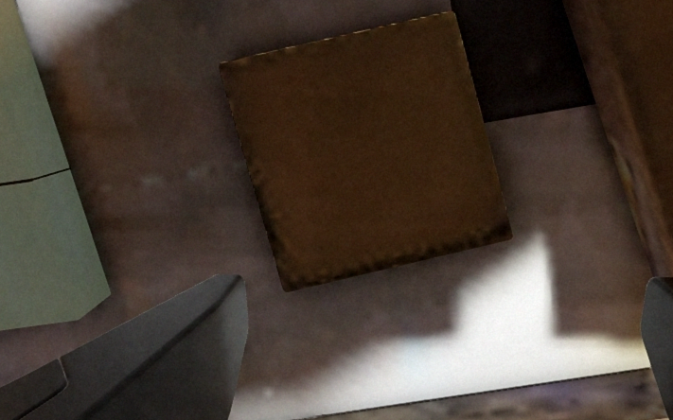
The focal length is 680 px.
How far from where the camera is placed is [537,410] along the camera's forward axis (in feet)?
0.498

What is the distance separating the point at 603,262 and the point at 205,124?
0.301ft

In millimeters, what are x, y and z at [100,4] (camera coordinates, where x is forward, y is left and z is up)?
(137, 45, 40)

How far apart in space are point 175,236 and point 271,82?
4.7 cm

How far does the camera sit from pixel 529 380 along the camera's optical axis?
160 millimetres

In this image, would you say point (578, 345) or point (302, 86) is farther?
point (578, 345)

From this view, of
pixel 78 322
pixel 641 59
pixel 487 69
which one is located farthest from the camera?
pixel 78 322

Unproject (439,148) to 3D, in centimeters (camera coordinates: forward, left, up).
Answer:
(12.5, -1.9, 1.1)

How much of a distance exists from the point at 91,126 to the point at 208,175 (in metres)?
0.025

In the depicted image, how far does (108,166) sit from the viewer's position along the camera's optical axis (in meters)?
0.148

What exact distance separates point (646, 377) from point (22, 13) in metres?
0.154

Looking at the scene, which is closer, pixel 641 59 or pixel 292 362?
pixel 641 59

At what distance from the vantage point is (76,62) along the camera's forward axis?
14.1 centimetres

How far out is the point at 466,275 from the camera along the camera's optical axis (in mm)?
152

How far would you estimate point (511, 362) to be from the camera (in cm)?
15.9

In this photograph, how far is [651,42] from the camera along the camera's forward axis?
0.115 metres

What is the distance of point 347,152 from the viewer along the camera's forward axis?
0.416 feet
